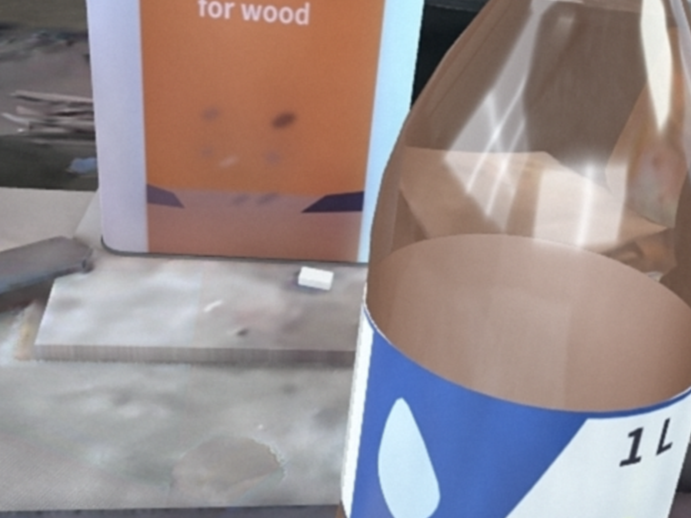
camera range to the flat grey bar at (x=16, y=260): 18.5 inches
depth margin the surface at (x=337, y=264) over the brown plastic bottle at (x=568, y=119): 14.8 inches
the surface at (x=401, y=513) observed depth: 6.0 inches
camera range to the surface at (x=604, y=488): 5.4 inches
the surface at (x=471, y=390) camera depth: 5.2 inches
